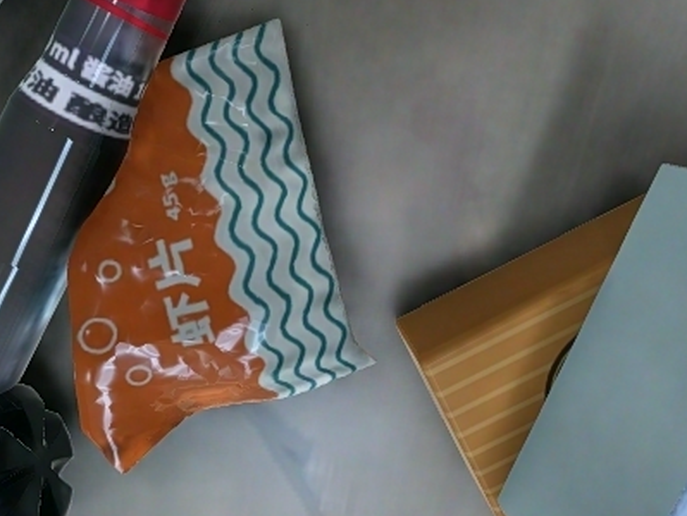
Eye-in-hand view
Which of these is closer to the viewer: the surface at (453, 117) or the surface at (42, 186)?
surface at (42, 186)
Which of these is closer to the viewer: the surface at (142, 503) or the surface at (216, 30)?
surface at (216, 30)
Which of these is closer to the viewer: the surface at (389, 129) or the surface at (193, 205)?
surface at (193, 205)
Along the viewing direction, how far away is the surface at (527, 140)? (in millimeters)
183
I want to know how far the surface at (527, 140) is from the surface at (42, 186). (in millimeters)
153
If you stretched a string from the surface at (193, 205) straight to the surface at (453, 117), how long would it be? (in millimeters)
91
